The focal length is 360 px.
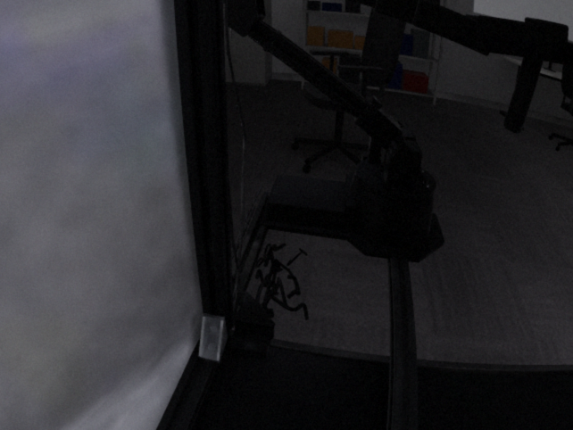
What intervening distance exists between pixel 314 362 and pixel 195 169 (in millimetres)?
203

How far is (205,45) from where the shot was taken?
0.16 metres

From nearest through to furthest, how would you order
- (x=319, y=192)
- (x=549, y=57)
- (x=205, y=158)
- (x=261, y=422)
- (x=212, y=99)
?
(x=212, y=99) < (x=205, y=158) < (x=261, y=422) < (x=549, y=57) < (x=319, y=192)

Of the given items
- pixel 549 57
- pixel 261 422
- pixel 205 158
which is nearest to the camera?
pixel 205 158

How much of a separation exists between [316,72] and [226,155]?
0.20m

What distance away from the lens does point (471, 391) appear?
274mm

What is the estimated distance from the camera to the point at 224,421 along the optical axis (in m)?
0.25

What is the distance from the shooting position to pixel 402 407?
0.24m

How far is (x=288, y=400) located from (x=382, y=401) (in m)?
0.08

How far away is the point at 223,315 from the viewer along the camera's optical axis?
0.890 ft

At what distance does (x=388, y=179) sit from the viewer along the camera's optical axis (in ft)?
1.24

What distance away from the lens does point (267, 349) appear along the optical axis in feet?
0.98

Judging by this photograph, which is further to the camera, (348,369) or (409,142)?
(409,142)

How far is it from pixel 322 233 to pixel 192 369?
22.2 cm

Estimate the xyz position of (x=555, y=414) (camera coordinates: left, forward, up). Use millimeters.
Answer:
(-267, 240, -186)

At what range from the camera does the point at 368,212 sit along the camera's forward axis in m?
0.40

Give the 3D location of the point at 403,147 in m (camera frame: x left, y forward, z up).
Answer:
(-0.121, 0.349, 0.067)

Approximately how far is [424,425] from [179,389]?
201 millimetres

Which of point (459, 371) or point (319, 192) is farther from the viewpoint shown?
point (319, 192)

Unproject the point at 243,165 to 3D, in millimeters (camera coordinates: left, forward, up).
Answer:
(36, 298, 42)

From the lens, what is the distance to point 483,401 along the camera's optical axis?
0.26 m

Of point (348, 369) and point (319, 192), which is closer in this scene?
point (348, 369)

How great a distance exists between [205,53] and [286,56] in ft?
0.69
